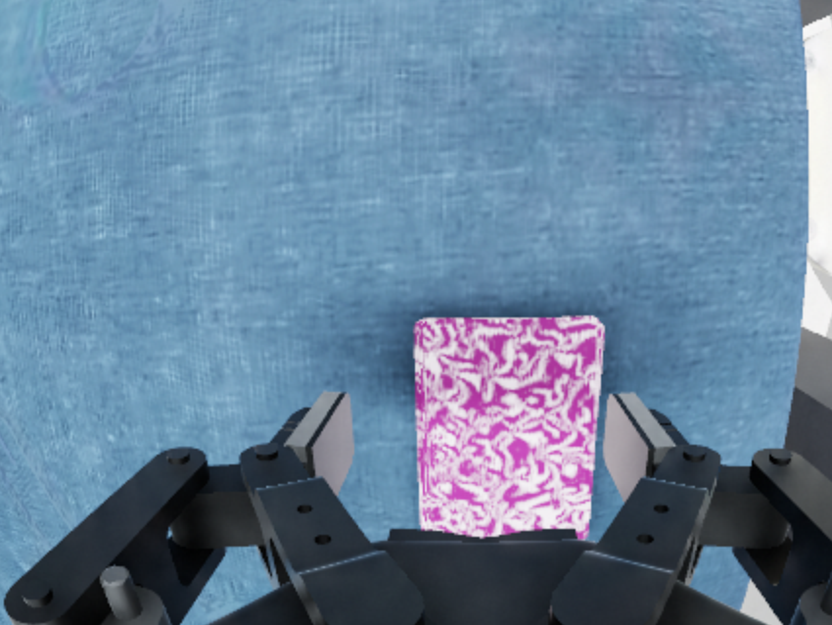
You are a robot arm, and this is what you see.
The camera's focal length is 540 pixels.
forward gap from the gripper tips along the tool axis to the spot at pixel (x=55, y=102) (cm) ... 3.0
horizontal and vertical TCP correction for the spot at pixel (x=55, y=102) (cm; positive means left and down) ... (16.9, -10.6)
